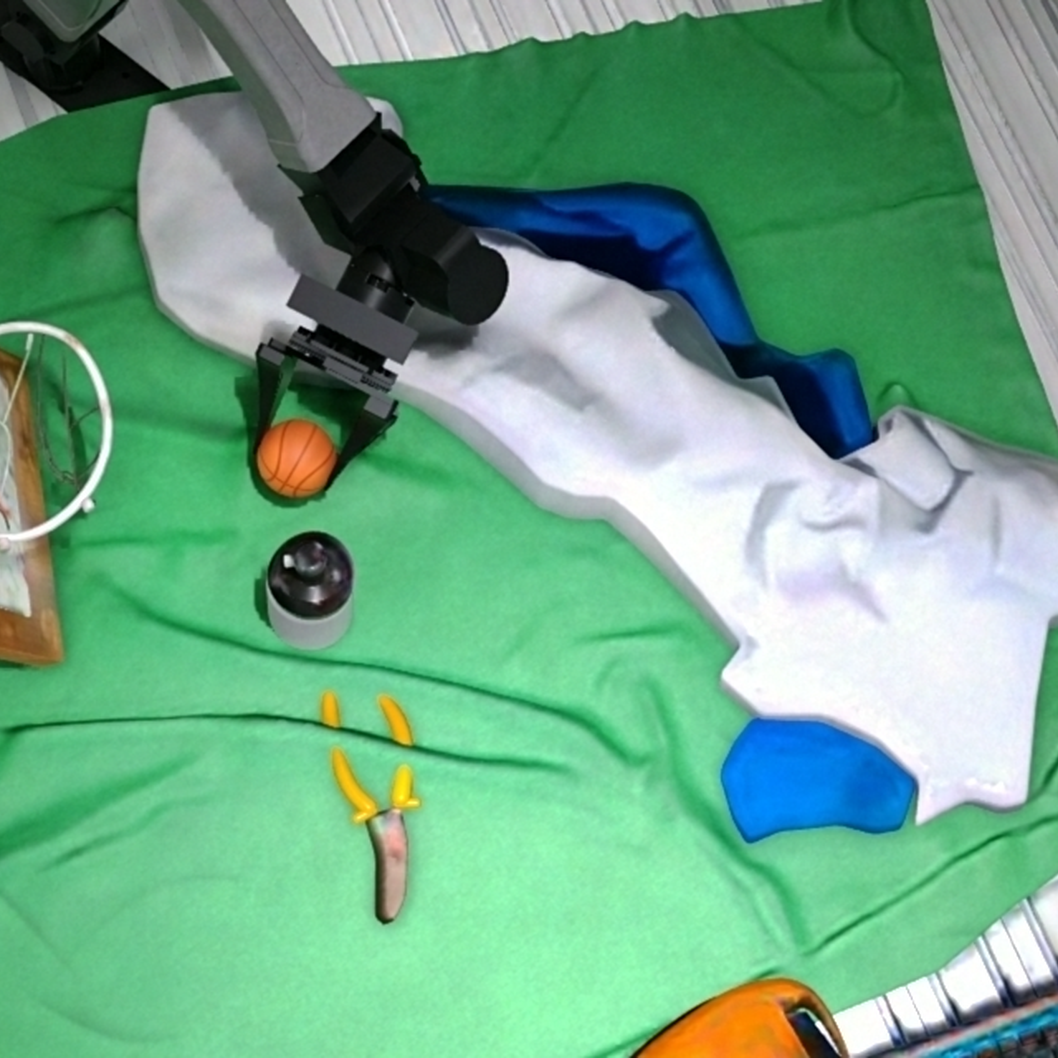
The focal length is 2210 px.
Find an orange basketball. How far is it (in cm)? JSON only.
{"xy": [306, 452], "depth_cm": 163.6}
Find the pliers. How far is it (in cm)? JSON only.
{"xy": [392, 895], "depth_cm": 162.6}
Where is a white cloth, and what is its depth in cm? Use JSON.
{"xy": [802, 559], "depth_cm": 168.8}
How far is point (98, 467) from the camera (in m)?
1.503
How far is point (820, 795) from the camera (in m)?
1.674
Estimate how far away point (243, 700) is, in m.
1.670
